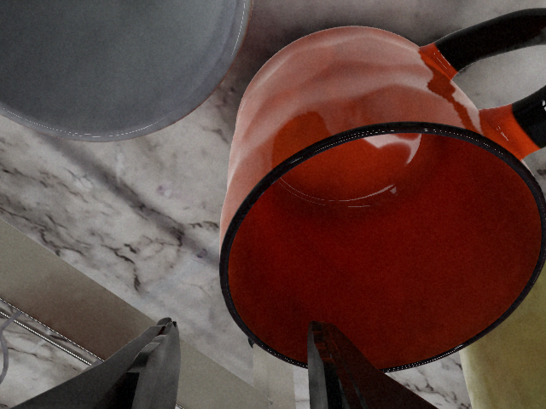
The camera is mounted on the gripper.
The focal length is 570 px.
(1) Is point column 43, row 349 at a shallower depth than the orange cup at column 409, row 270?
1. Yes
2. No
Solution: 2. No
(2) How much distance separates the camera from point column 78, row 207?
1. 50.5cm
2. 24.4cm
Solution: 2. 24.4cm
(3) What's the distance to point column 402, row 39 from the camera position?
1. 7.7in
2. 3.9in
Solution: 1. 7.7in
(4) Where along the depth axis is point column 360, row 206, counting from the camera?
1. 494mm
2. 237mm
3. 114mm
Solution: 2. 237mm
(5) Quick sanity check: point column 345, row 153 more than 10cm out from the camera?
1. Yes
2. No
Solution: 1. Yes
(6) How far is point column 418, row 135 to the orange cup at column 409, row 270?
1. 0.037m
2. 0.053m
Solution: 2. 0.053m
